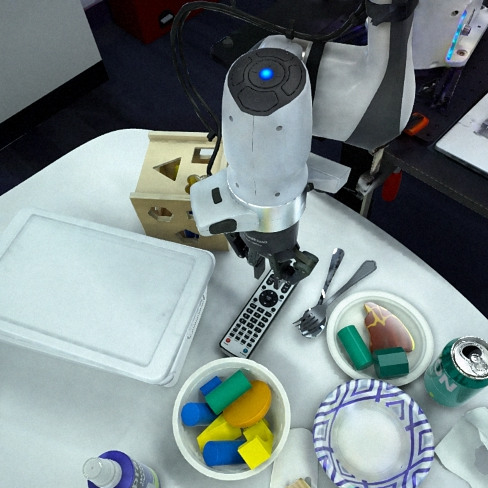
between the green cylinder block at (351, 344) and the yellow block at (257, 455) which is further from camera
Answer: The green cylinder block
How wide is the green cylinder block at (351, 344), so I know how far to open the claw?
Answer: Approximately 1.1 inches
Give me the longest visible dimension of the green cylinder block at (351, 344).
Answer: Approximately 2.5 inches
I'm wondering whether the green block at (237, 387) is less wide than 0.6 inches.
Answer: No
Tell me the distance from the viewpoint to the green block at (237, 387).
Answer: Approximately 25.1 inches
